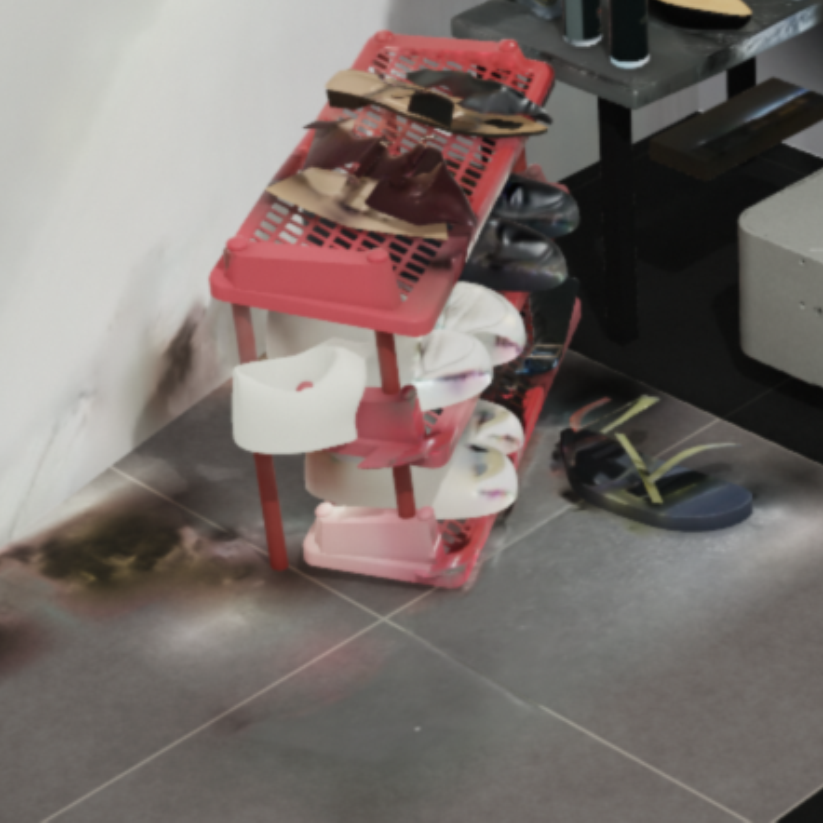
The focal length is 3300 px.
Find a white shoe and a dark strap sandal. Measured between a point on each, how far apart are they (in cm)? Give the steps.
White shoe: pixel (259, 403), depth: about 384.1 cm
Dark strap sandal: pixel (589, 458), depth: about 419.6 cm
Gap in the image plane: about 39.6 cm
Depth gap = 419.6 - 384.1 = 35.5 cm
Distance = sqrt(gap in the image plane^2 + depth gap^2) = sqrt(39.6^2 + 35.5^2) = 53.2 cm
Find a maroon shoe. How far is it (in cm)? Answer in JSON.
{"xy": [380, 196], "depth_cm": 395.0}
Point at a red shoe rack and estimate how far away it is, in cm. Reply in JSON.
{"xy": [378, 539], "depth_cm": 396.8}
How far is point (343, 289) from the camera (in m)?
3.815
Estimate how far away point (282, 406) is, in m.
3.842
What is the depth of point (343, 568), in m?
3.992
